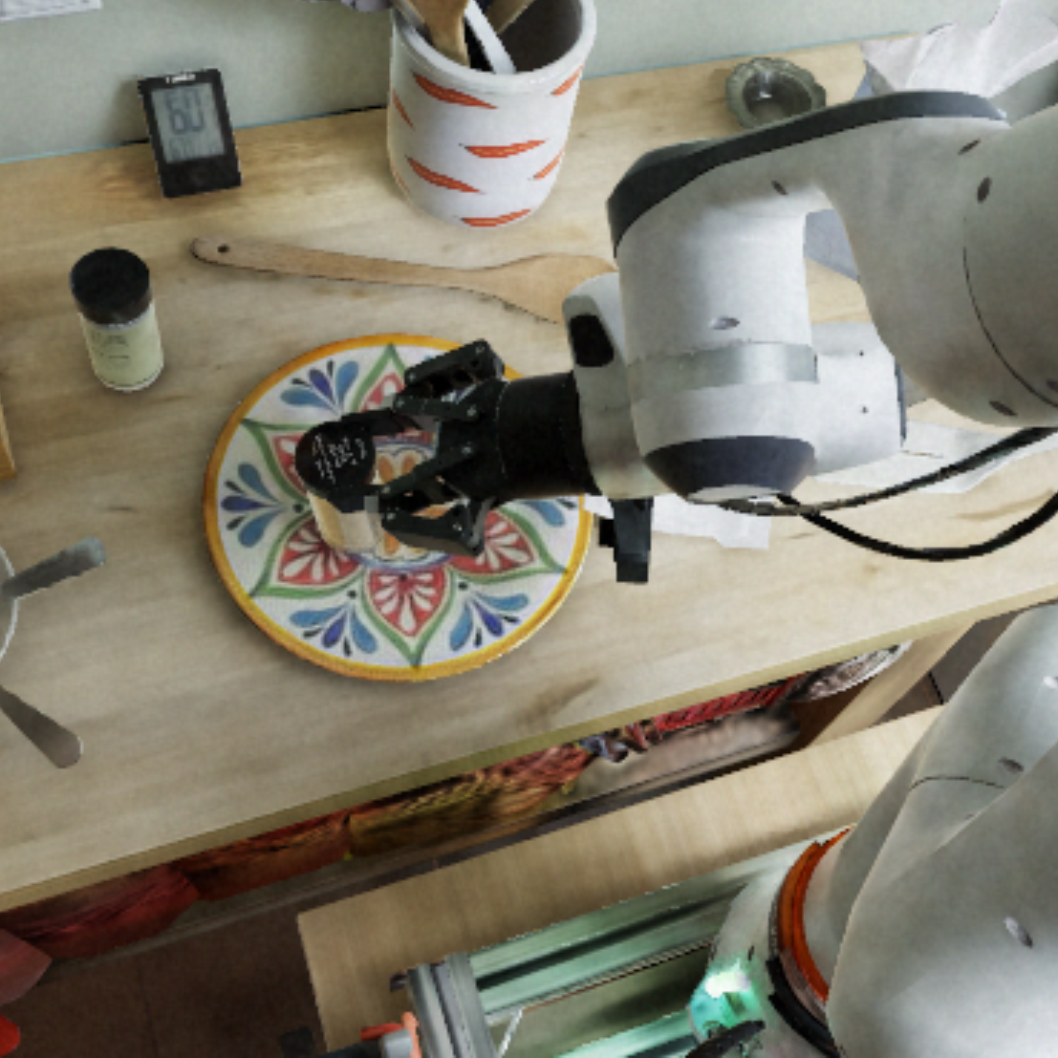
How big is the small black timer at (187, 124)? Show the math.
Actual size: about 8.8 cm
Edges: (177, 72), (201, 191)
Size in the image = sqrt((201 - 177)^2 + (191 - 72)^2) = 121 px
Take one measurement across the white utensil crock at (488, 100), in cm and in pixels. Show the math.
Actual size: about 13.5 cm
Edges: (390, 100), (573, 100)
Size in the image = 573 - 390 = 183 px
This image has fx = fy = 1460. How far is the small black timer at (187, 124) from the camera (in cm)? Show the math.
Depth = focal length * actual size / size in the image = 1460 * 8.8 / 121 = 106.2 cm
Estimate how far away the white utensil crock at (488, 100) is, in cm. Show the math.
Depth = focal length * actual size / size in the image = 1460 * 13.5 / 183 = 107.7 cm
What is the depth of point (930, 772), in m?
0.666
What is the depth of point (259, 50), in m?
1.090
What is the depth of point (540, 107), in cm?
103.4
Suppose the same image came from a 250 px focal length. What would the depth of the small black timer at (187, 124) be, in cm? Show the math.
Depth = focal length * actual size / size in the image = 250 * 8.8 / 121 = 18.2 cm
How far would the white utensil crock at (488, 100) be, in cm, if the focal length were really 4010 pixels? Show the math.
Depth = focal length * actual size / size in the image = 4010 * 13.5 / 183 = 295.8 cm
